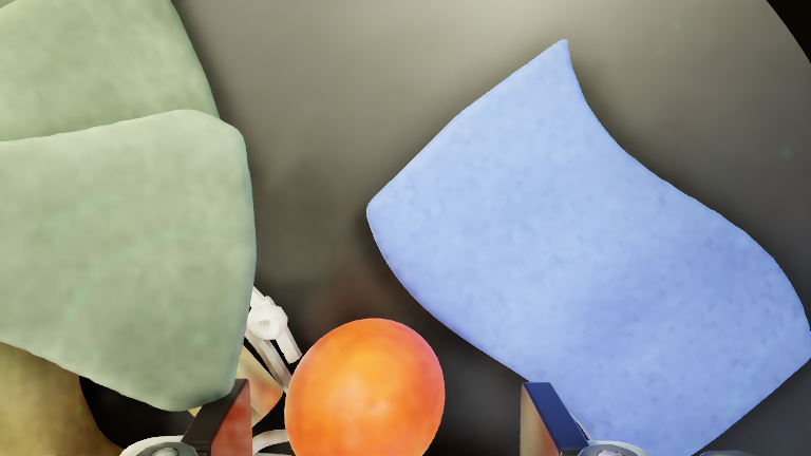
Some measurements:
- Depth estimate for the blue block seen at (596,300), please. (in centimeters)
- 19.6cm
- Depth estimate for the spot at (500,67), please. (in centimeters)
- 20.3cm
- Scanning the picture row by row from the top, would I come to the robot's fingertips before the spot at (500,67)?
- No
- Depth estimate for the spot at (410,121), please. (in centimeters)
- 20.5cm
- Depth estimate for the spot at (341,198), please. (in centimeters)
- 20.9cm
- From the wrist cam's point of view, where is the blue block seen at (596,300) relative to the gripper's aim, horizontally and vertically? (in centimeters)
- Right: 5.6cm and up: 2.3cm
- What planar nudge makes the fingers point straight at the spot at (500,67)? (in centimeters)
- Right: 3.1cm and up: 8.5cm
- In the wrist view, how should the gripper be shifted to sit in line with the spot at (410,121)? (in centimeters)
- Right: 0.6cm and up: 7.0cm
